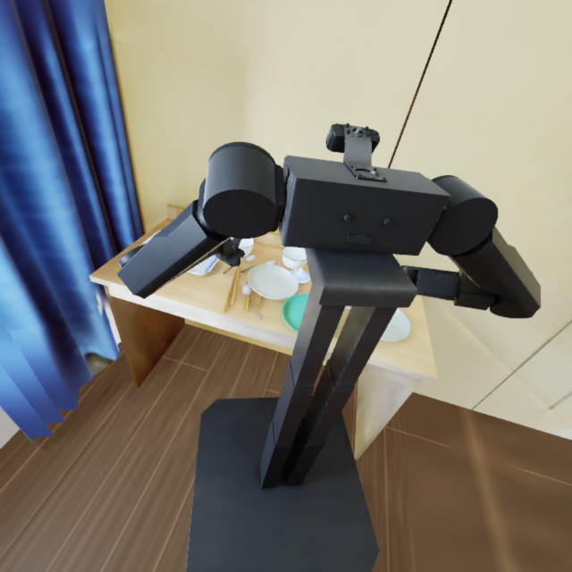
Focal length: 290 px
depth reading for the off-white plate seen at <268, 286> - 107.8 centimeters
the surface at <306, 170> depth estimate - 45.0 centimeters
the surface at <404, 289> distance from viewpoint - 45.3 centimeters
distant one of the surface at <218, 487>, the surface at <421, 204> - the surface at <218, 487>
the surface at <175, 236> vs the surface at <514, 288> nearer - the surface at <175, 236>
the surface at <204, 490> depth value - 99.4 centimeters
